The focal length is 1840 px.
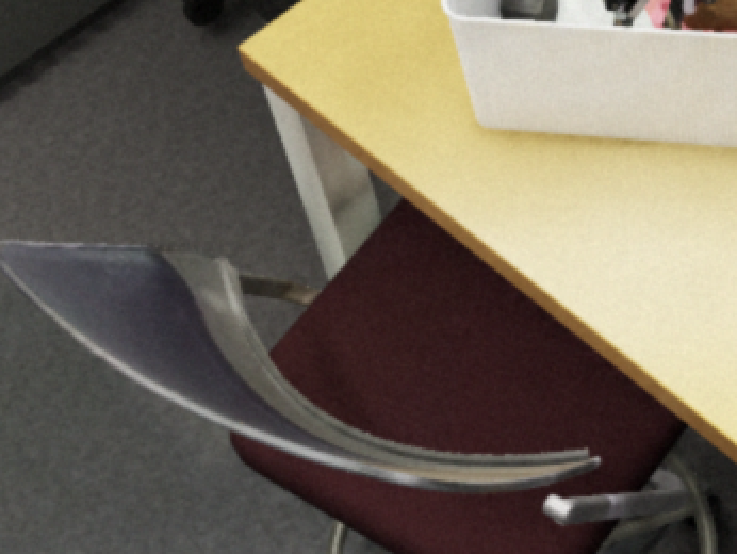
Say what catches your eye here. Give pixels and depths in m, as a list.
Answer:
- chair [463, 437]: 1.855 m

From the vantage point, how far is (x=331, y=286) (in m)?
1.998

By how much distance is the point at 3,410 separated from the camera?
294.3 cm

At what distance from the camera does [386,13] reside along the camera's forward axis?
1884mm

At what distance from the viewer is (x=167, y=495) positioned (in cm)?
279.3

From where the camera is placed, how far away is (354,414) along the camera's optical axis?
1895mm

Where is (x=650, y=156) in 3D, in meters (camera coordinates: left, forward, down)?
(-0.264, 1.713, -0.113)

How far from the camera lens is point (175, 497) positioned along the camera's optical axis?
2787mm

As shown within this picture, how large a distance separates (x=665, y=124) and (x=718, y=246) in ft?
0.434

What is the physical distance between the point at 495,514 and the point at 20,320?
143.2cm

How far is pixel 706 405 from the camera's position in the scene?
60.75 inches

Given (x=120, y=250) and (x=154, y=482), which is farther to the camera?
(x=154, y=482)

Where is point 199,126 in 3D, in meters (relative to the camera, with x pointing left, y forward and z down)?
(0.291, 3.226, -0.260)

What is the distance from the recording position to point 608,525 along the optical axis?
1.784m

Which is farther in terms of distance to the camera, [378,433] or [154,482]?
[154,482]

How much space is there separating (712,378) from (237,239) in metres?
1.593

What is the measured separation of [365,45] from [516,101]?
0.696 ft

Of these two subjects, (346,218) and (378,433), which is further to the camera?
(346,218)
